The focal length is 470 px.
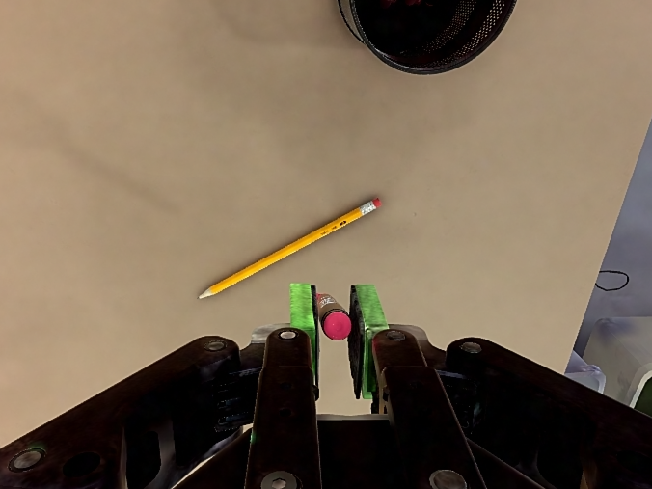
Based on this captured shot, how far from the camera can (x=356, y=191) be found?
38.3 cm

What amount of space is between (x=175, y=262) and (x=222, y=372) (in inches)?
12.26

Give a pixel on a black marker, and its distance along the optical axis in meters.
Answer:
(340, 324), 0.144 meters

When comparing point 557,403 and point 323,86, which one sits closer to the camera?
point 557,403

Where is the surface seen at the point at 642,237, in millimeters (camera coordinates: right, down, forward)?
(944, -20, 1447)

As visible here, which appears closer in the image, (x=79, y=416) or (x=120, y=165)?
(x=79, y=416)

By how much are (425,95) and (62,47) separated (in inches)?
10.17

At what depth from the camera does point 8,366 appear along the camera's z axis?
455mm

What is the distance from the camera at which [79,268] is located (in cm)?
40.7

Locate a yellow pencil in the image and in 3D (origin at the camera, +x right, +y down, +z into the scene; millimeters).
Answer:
(373, 203), at (38, -33, 382)

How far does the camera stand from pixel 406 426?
84 mm

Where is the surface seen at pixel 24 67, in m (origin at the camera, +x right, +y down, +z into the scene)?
(-0.213, -0.125, 0.328)

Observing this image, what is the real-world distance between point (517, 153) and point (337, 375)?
0.265 metres

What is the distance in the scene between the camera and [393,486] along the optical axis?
7.9 cm

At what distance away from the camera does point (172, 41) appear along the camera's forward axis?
0.325m

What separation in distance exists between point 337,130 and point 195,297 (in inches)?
7.71

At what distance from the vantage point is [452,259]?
16.41 inches

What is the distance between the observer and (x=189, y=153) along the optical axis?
1.189ft
